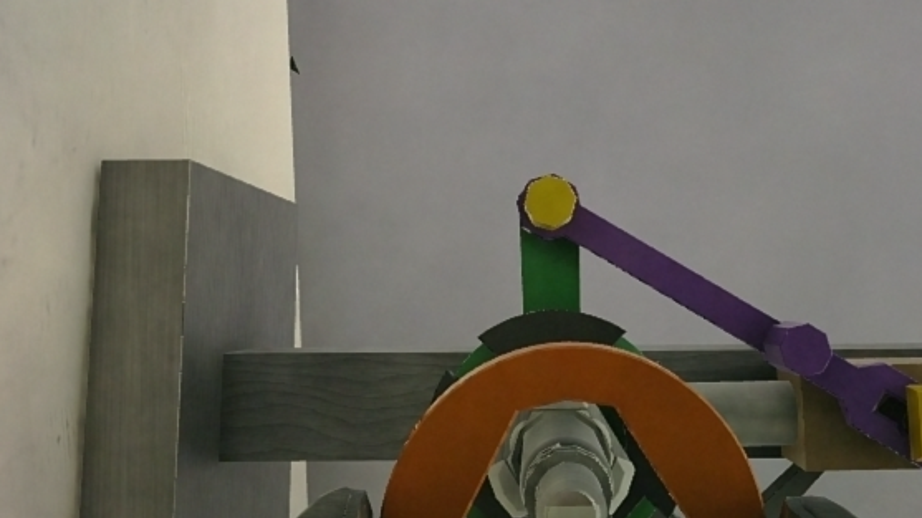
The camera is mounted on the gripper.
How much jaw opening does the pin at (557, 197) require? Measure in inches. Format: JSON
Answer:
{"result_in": 0.5}
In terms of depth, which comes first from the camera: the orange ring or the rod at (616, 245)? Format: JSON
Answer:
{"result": "orange ring"}
